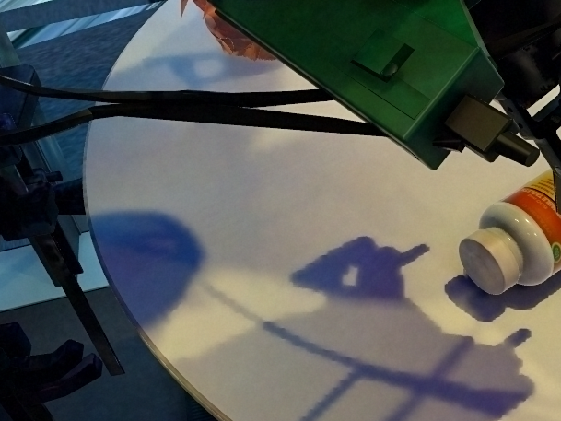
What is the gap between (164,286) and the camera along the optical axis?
1.671 feet

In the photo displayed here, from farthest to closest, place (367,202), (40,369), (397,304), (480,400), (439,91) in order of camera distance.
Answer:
(40,369)
(367,202)
(397,304)
(480,400)
(439,91)

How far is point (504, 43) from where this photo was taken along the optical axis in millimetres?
244

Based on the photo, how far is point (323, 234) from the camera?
52.2 cm

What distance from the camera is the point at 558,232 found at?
429 millimetres

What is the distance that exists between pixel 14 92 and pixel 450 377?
25.87 inches

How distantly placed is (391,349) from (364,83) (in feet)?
0.80

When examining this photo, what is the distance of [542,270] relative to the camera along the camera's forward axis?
432 mm

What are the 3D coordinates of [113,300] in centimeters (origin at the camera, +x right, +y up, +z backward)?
(-43.7, -23.7, -193.6)

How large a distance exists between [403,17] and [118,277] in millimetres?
340

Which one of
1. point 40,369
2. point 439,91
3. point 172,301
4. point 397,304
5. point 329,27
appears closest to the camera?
point 439,91

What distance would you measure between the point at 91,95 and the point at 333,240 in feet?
0.83

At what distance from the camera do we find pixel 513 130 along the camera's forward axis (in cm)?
21.7

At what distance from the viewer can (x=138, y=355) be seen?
179.6cm

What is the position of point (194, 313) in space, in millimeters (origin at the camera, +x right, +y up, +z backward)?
(-57, -68, -487)

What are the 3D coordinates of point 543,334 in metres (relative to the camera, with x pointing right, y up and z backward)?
(0.157, -0.074, -0.435)

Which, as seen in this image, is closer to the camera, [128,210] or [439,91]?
[439,91]

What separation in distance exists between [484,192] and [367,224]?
3.52 inches

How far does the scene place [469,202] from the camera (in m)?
0.52

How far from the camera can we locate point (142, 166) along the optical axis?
0.61 m

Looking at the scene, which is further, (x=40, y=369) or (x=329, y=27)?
(x=40, y=369)

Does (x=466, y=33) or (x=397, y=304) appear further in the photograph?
(x=397, y=304)

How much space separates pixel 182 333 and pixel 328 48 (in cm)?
27.3
